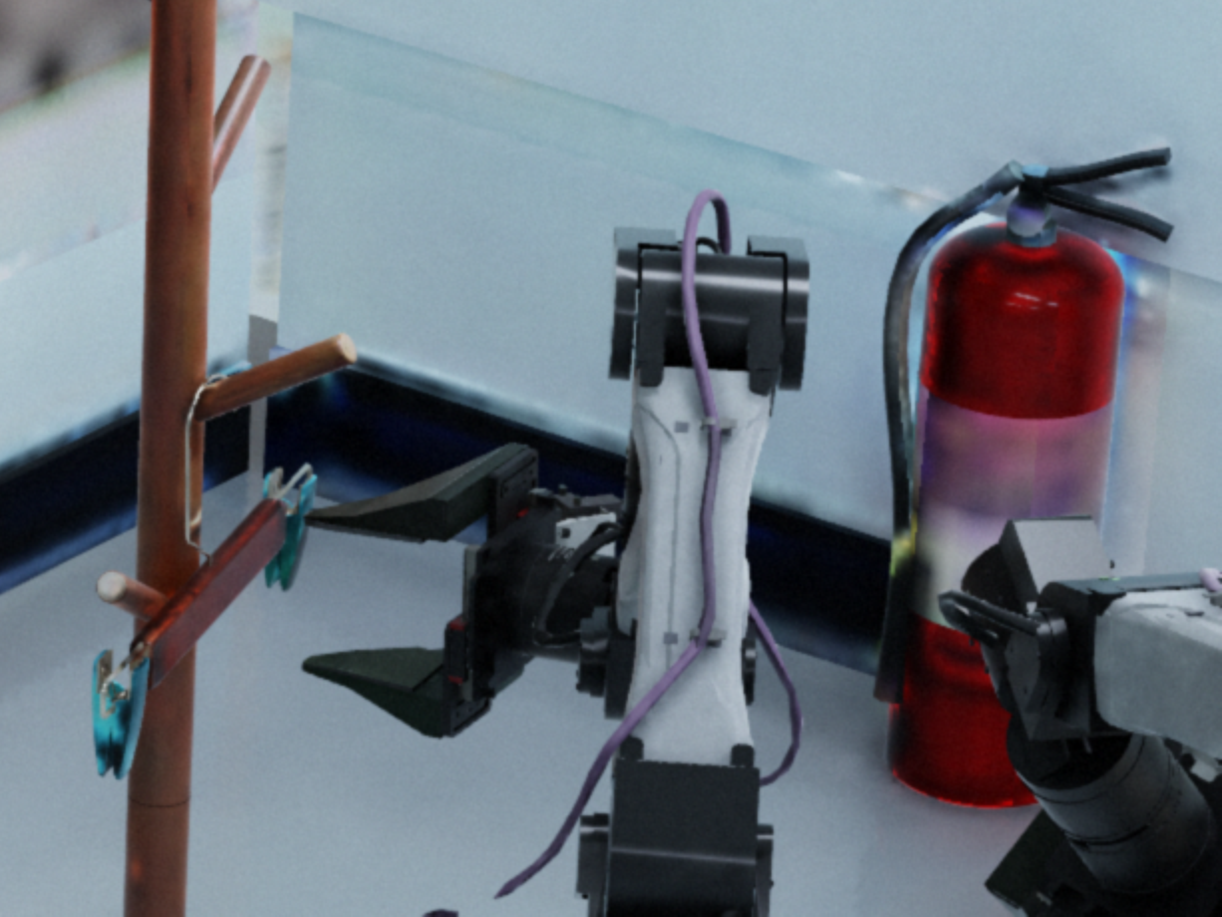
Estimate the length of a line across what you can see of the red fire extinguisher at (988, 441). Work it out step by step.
Actual span: about 46.6 cm
Edge pixels: (909, 787), (1051, 167)
Span in pixels = sqrt((1051 - 909)^2 + (787 - 167)^2) = 636 px
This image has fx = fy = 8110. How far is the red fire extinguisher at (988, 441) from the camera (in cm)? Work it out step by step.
Distance from the camera = focal length * actual span / span in pixels = 8110 * 46.6 / 636 = 594.2 cm
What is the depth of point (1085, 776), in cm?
335.7
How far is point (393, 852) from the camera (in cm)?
563.8
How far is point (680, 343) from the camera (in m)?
3.776
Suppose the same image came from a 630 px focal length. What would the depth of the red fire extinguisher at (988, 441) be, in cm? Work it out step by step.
Distance from the camera = focal length * actual span / span in pixels = 630 * 46.6 / 636 = 46.2 cm
